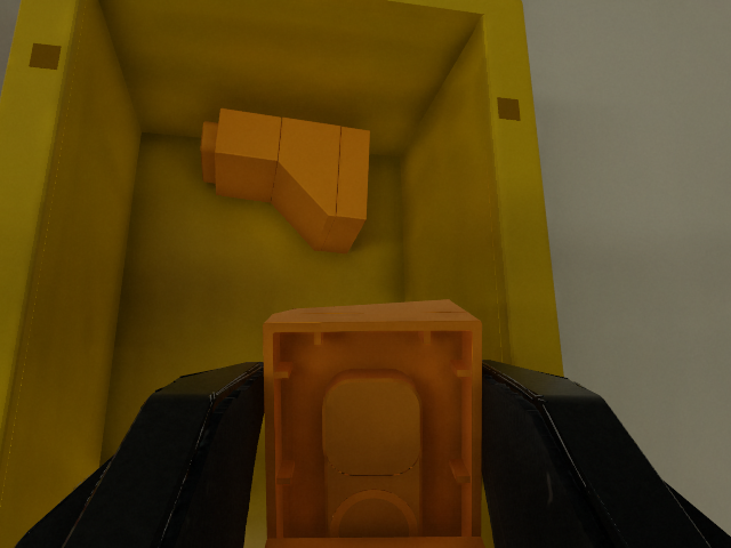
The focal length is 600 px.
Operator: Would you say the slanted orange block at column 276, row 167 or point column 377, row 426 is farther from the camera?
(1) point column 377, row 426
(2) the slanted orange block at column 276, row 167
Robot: 2
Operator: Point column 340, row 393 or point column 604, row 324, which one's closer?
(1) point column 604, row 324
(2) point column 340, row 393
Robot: 2
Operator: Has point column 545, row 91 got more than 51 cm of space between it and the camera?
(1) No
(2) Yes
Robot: 1
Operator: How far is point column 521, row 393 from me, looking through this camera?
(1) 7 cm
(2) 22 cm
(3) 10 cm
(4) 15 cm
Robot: 1
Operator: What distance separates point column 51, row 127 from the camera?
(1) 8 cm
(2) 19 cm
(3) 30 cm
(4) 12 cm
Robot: 4
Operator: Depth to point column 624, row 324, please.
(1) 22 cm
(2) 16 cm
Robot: 1
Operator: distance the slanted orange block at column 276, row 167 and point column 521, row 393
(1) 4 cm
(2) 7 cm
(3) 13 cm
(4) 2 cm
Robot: 3
